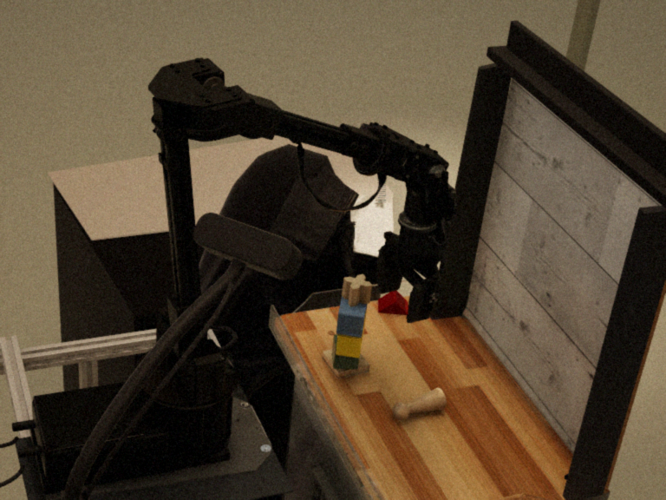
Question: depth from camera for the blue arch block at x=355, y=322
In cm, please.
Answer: 127

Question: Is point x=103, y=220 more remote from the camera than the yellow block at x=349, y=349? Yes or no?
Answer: yes

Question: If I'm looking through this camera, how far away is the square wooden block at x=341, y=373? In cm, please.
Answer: 133

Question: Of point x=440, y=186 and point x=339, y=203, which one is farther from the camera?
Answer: point x=339, y=203

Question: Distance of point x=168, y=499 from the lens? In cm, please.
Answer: 110

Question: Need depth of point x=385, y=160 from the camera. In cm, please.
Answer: 109

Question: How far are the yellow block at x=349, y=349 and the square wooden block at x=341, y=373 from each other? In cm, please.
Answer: 5

